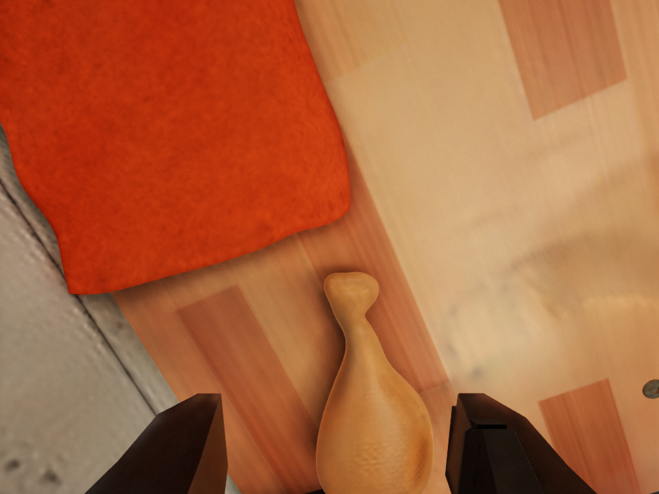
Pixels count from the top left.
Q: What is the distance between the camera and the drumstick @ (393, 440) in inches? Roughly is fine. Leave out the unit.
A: 5
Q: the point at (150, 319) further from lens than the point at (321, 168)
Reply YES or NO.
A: YES
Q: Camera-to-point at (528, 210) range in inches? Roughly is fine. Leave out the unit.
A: 5
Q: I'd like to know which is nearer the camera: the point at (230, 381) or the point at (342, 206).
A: point at (342, 206)
